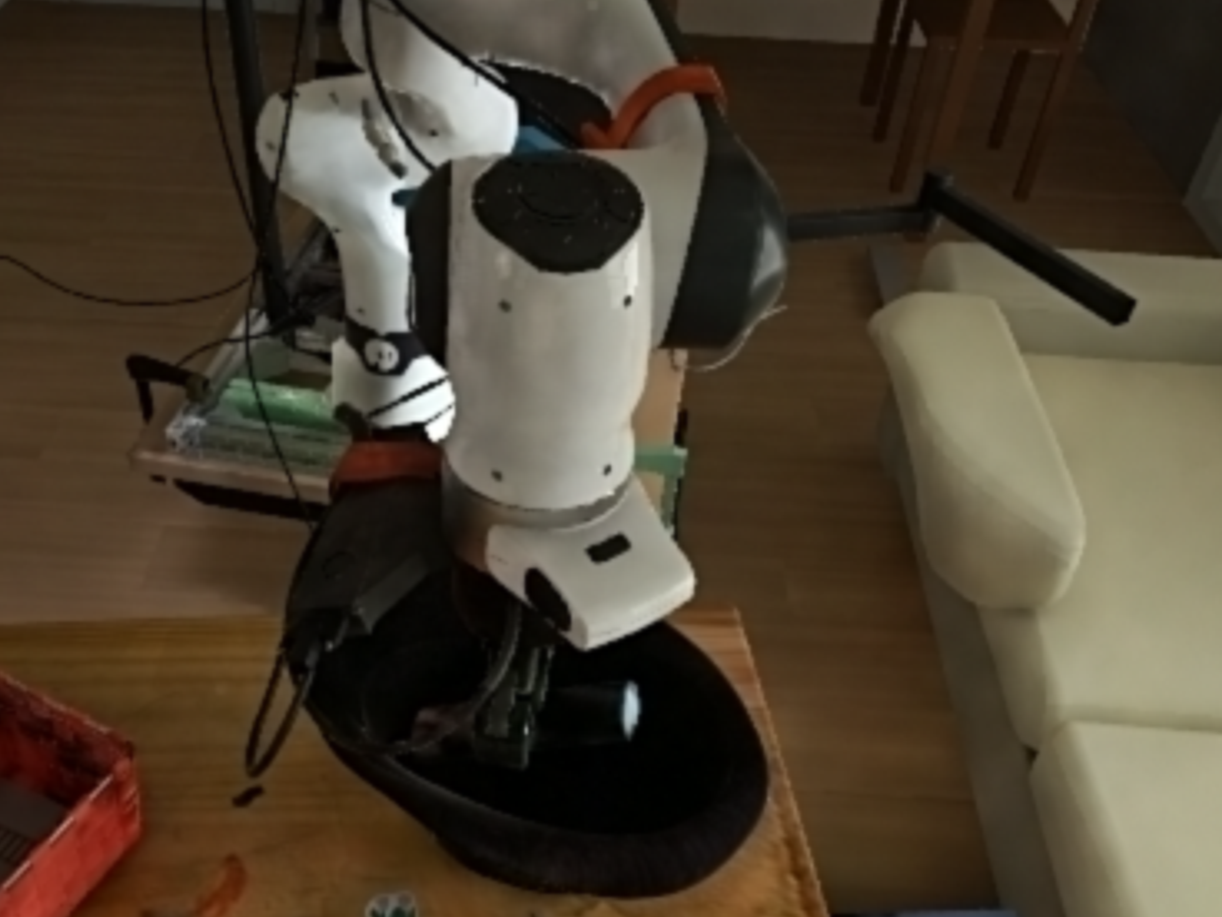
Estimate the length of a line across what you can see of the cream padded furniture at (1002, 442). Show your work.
Actual size ~ 20.8 cm
Endpoints: (913, 466), (1051, 430)
Size in the image = sqrt((1051 - 913)**2 + (466 - 430)**2) = 143 px
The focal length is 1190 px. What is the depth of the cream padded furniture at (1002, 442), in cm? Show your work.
Distance from the camera = focal length * actual size / size in the image = 1190 * 20.8 / 143 = 173.1 cm
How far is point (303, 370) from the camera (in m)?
1.513
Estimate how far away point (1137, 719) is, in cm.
158.5
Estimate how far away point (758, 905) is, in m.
0.717
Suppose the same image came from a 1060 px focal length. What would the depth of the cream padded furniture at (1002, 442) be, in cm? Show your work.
Distance from the camera = focal length * actual size / size in the image = 1060 * 20.8 / 143 = 154.2 cm
